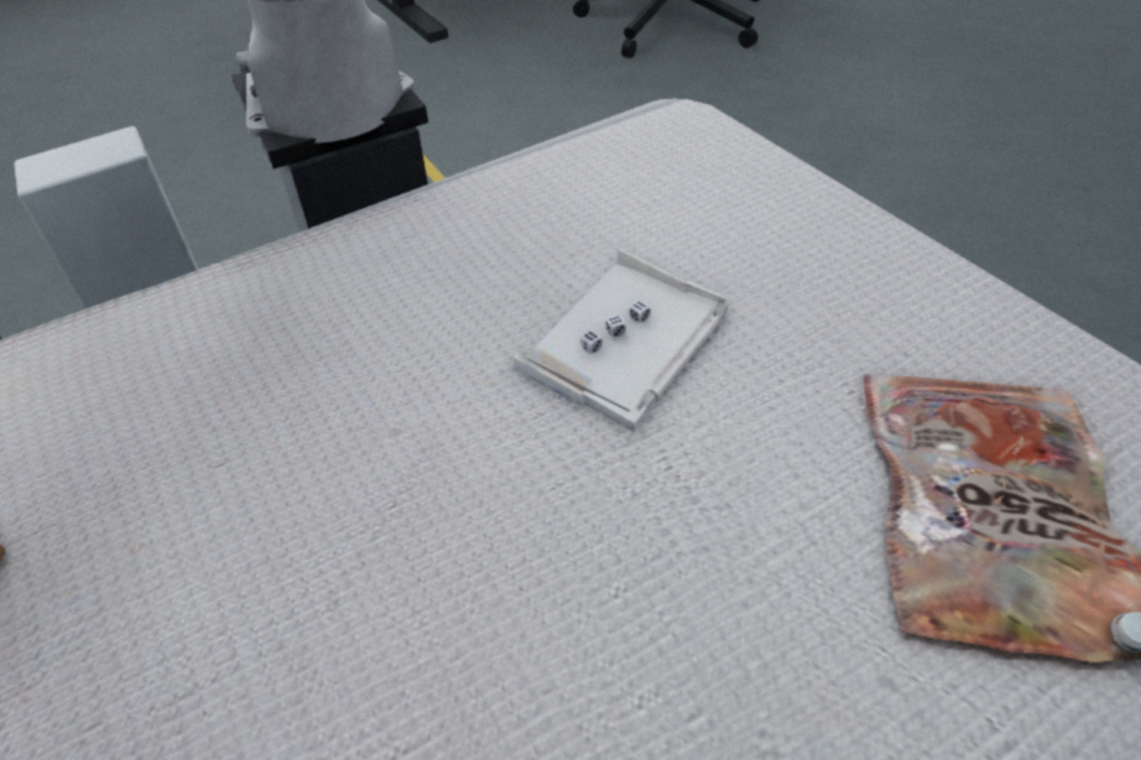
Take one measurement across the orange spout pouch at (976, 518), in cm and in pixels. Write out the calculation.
Real size ≈ 12.2 cm
Opposite edges: (886, 518), (1109, 518)
Apparent size = 1109 − 886 = 223 px
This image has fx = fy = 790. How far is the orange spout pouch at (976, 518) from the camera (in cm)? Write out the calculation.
Depth = focal length × real size ÷ apparent size = 790 × 12.2 ÷ 223 = 43.2 cm
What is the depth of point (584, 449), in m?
0.507
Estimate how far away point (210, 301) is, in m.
0.649
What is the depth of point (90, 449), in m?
0.540
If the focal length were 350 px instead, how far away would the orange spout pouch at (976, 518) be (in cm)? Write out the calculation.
Depth = focal length × real size ÷ apparent size = 350 × 12.2 ÷ 223 = 19.1 cm
